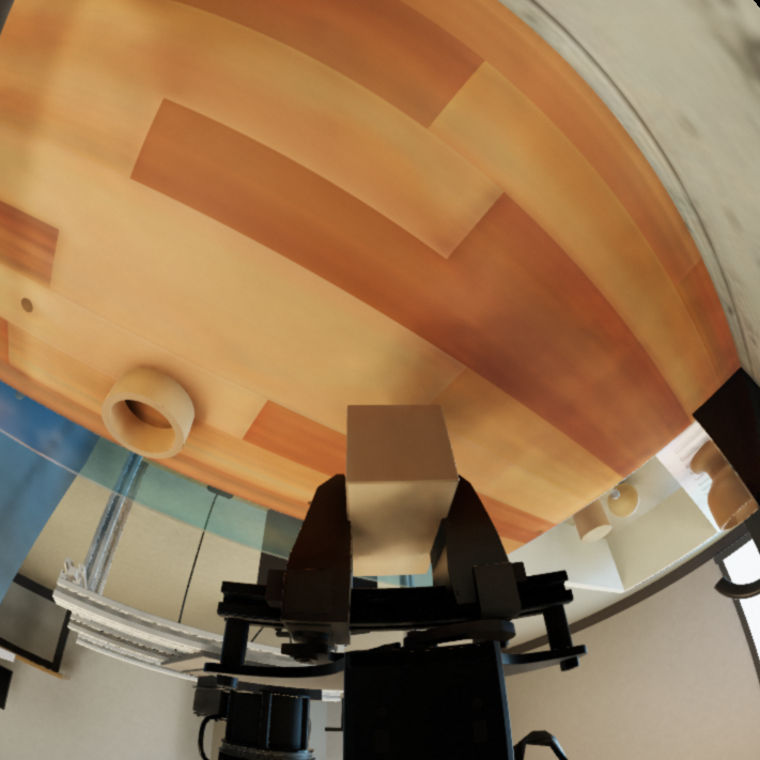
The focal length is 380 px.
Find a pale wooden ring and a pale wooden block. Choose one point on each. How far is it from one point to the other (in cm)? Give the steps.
Pale wooden ring: at (155, 392), depth: about 14.1 cm
Pale wooden block: at (389, 518), depth: about 10.4 cm
Offset across the image: about 9.7 cm
Depth offset = 14.1 - 10.4 = 3.7 cm
Straight-line distance = sqrt(offset across the image^2 + depth offset^2) = sqrt(9.7^2 + 3.7^2) = 10.4 cm
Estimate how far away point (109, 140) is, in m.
0.088
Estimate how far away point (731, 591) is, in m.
0.186
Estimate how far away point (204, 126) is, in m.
0.090
